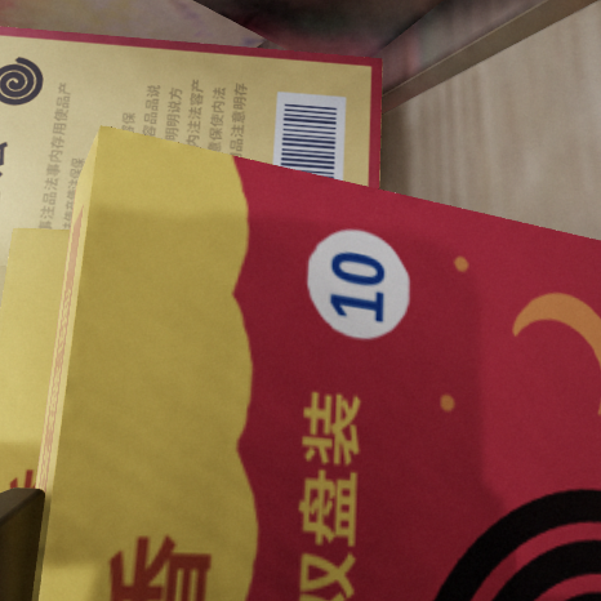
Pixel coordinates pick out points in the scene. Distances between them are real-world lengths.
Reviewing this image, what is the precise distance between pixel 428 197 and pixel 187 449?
6.41 inches

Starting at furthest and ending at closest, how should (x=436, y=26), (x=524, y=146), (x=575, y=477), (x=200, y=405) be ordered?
(x=436, y=26) → (x=524, y=146) → (x=575, y=477) → (x=200, y=405)

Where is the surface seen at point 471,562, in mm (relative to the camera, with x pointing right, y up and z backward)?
(26, -40, -123)

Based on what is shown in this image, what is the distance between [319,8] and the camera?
26.7 cm

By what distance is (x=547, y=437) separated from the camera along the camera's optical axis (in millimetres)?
134

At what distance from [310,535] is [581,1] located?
0.618 feet

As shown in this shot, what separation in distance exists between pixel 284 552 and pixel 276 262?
0.136ft

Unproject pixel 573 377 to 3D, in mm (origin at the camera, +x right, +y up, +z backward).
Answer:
(47, -13, -139)

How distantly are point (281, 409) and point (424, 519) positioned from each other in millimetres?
28

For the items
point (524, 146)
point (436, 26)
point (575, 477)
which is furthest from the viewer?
point (436, 26)

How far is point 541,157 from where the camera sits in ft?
0.735

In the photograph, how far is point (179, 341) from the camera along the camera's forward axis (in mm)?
114

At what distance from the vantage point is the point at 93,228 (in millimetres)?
113

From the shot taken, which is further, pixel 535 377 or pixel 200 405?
pixel 535 377

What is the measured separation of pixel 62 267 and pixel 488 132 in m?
0.129

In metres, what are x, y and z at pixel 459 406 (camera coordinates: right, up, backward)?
(0.025, -0.017, -0.129)

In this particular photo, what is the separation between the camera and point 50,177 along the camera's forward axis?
247 millimetres

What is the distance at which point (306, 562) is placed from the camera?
0.113 meters

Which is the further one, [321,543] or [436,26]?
[436,26]

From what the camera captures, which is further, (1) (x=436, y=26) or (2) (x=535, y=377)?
(1) (x=436, y=26)

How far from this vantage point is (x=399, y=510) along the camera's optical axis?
4.74 inches

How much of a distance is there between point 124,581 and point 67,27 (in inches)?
11.52

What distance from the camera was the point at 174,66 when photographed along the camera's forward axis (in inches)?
10.20
